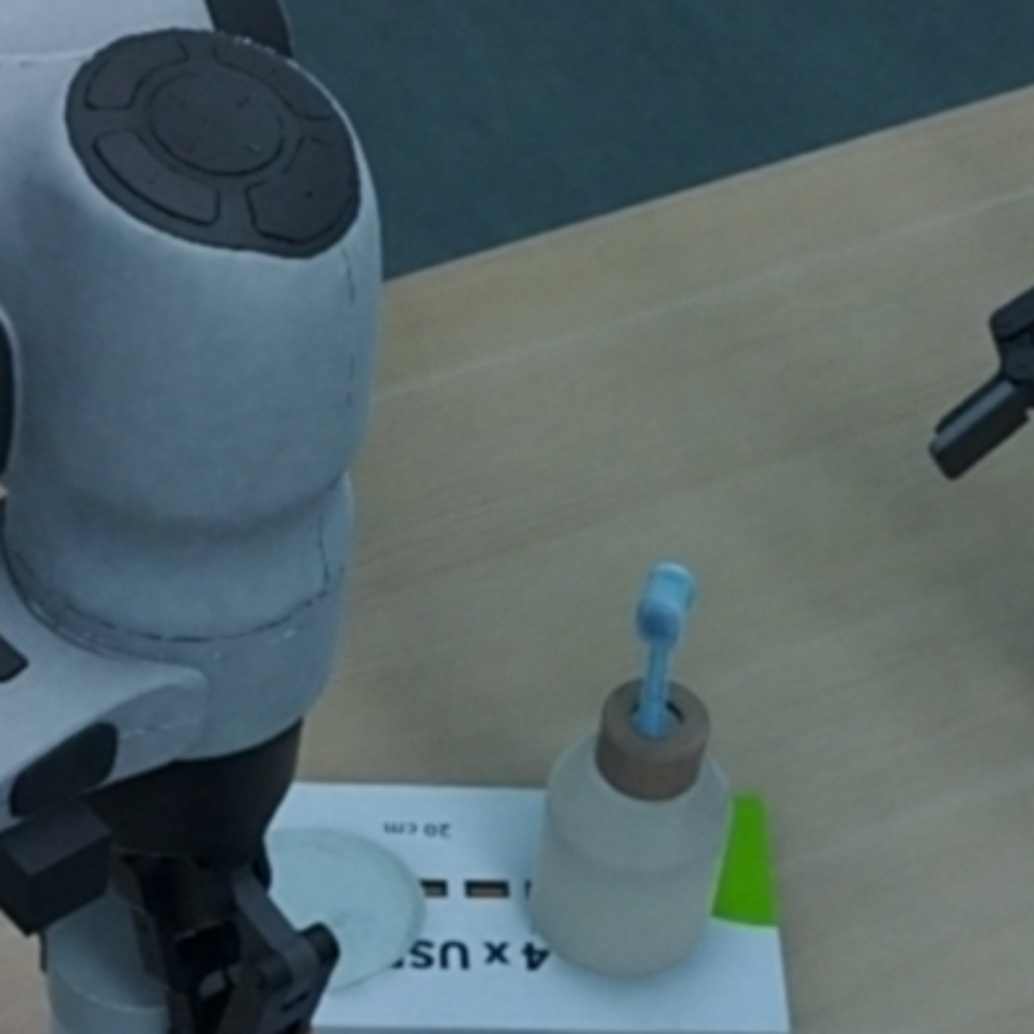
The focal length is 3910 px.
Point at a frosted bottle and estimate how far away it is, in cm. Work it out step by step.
Location: (663, 862)
Edges: (536, 842), (716, 877)
Apparent size = sqrt((716 - 536)^2 + (877 - 842)^2) = 183 px
Real size ≈ 6.4 cm
Distance from the camera = focal length * real size / apparent size = 3910 * 6.4 / 183 = 136.7 cm
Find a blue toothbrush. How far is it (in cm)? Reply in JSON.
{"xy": [653, 606], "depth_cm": 125.0}
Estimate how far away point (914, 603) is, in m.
1.563
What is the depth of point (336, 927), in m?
1.376
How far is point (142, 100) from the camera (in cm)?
90.5
